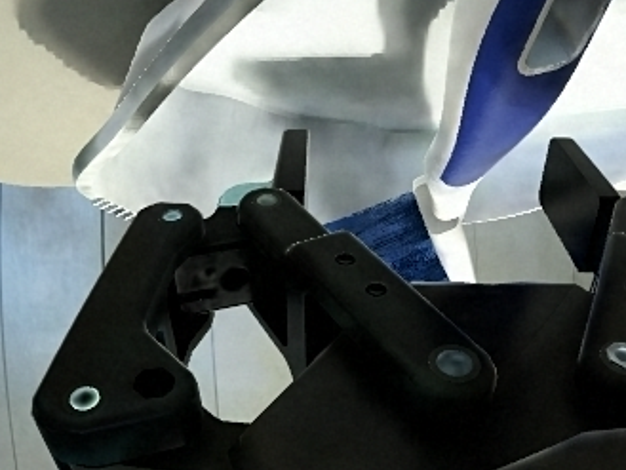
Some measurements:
(1) Order point (276, 314) and point (503, 23) by distance to the camera: which is closest? Reply in plain English.
Solution: Closer: point (503, 23)
(2) Looking at this photo, what's the depth of point (257, 198)? Answer in cm. Reply in plain English.
Solution: Close to 12.0cm.
(3) How far does point (101, 313) lie from the point of view of this shot? Answer in cm. Reply in plain English.
Solution: Close to 9.1cm.
